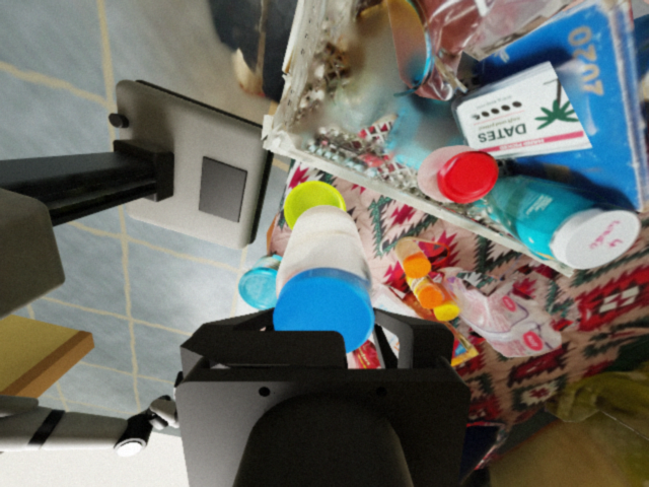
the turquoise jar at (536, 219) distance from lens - 307 mm
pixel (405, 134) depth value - 375 mm
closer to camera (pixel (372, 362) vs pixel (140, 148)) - Pixel (372, 362)
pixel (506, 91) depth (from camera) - 277 mm
